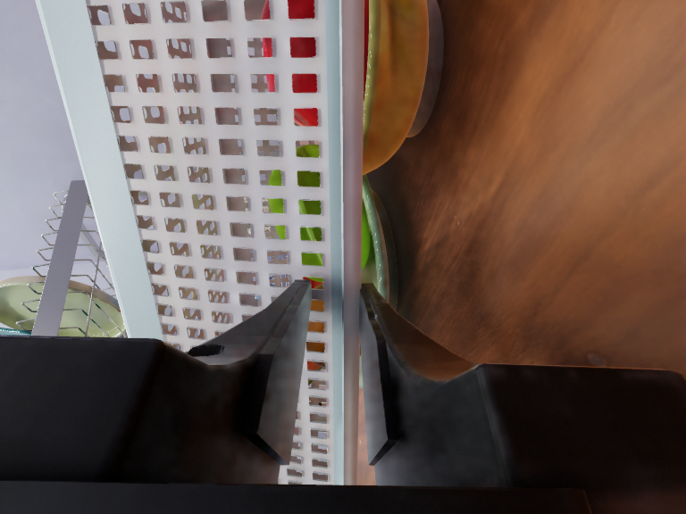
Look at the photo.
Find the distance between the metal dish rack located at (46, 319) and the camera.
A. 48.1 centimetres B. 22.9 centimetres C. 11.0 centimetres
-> A
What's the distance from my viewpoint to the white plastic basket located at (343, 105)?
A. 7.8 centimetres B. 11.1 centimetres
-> B
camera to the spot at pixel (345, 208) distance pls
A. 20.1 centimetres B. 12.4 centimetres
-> B
